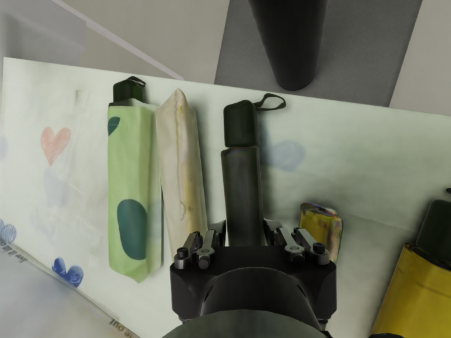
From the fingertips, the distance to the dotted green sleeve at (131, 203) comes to 15 centimetres.
